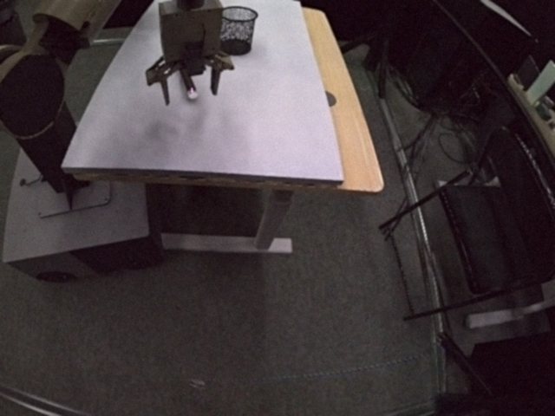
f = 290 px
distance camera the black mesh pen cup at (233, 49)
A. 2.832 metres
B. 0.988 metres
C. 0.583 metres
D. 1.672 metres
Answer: C.
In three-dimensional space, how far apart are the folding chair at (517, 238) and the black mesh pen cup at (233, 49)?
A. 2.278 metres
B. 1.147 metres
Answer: B.
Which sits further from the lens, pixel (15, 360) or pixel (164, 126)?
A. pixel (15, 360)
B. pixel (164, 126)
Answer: A.
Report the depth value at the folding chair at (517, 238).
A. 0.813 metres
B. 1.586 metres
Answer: A.
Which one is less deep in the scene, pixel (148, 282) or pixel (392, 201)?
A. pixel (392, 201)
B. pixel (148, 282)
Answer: B.
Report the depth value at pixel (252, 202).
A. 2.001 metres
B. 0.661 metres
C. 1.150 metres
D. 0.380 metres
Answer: C.
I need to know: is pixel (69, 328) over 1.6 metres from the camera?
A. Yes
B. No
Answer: B.
